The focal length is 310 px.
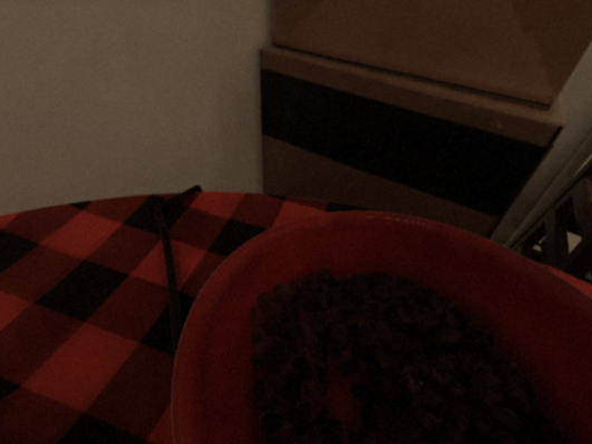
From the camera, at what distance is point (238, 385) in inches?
4.41

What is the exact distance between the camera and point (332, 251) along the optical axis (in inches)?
6.47

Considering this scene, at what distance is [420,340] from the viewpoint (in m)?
0.140

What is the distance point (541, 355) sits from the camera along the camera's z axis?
12.8 centimetres

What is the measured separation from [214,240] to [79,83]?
0.316 metres

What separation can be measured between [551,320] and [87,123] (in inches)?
20.72

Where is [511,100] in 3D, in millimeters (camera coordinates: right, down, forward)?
(354, -199, 484)

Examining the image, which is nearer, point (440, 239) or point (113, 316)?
point (440, 239)

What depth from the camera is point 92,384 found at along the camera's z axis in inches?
6.96

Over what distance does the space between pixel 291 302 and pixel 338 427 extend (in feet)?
0.182

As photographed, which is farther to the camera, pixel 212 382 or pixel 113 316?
pixel 113 316

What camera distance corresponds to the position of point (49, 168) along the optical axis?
0.415 metres

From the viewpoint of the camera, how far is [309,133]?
26.83 inches

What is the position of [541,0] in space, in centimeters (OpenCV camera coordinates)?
(34.1, -30.7, 40.6)

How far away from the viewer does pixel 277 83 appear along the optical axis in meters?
0.655

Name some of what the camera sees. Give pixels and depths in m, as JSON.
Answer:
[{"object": "power cord", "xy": [176, 322], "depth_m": 0.191}]

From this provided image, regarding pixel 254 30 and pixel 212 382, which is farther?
pixel 254 30

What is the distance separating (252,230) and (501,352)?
0.195 metres
